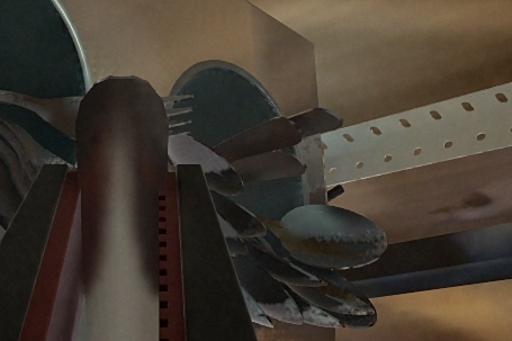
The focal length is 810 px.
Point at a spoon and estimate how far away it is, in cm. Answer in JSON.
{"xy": [323, 235], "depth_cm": 43.4}
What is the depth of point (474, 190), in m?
0.69
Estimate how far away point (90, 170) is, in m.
0.14
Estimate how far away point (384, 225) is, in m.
0.77
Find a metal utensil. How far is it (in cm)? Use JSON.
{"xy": [281, 161], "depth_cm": 34.9}
